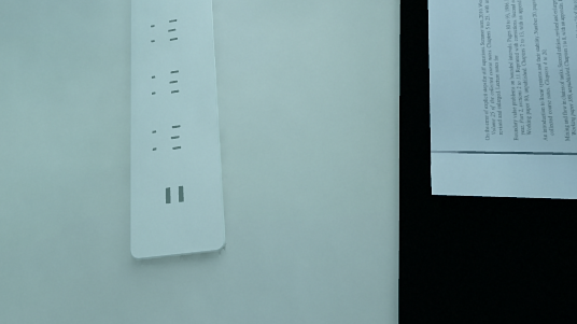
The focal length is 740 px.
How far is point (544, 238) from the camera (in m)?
0.421
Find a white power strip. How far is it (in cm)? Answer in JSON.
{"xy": [168, 213], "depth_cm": 48.6}
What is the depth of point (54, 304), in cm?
48.3
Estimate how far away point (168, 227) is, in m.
0.482
